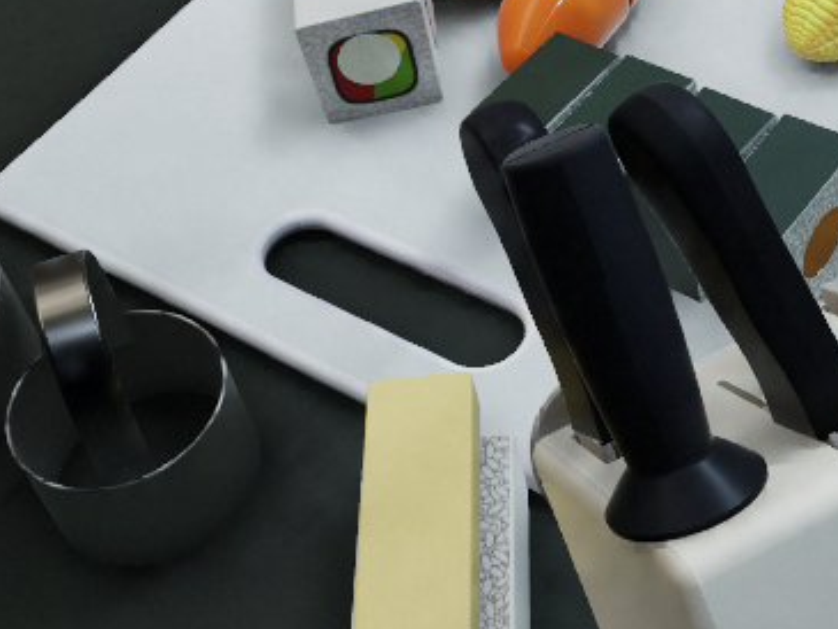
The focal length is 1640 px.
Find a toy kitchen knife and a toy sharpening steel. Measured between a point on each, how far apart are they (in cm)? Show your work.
Toy kitchen knife: at (770, 315), depth ≈ 22.7 cm
Toy sharpening steel: at (683, 478), depth ≈ 22.5 cm
Difference across the image ≈ 2.6 cm
Depth difference = 22.7 − 22.5 = 0.2 cm
Distance = √(difference across the image² + depth difference²) = √(2.6² + 0.2²) = 2.6 cm
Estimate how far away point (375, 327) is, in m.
0.430
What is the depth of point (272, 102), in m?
0.497
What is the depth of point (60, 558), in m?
0.408
